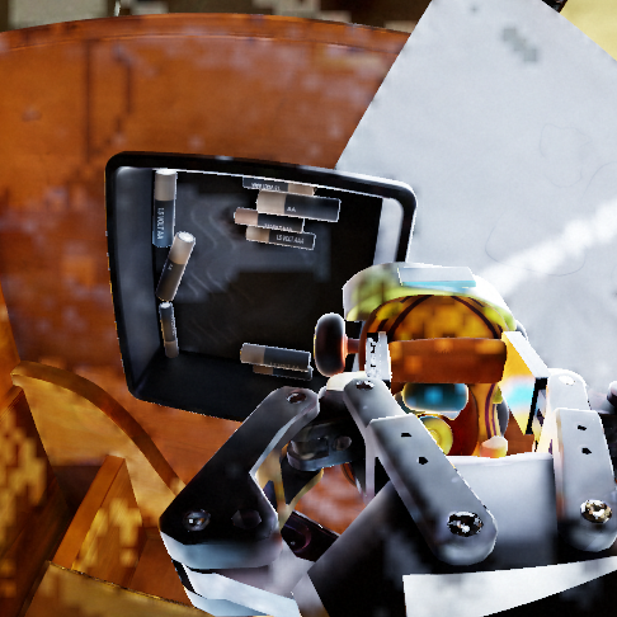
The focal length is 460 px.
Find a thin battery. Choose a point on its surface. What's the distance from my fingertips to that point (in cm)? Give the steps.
Where the fingertips would meet: at (442, 354), depth ≈ 17.1 cm
Thin battery: at (281, 239), depth ≈ 26.9 cm
Ahead = object depth - fingertip depth = 26.9 - 17.1 = 9.8 cm
Right of the fingertips ≈ -7.9 cm
Down from the fingertips ≈ -6.4 cm
Straight-line distance = √(ahead² + right² + down²) = √(9.8² + (-7.9)² + (-6.4)²) = 14.1 cm
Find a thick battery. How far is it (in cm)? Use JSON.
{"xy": [178, 245], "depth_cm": 26.9}
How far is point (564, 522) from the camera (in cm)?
7.2
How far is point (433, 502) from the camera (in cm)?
7.7
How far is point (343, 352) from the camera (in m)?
0.204
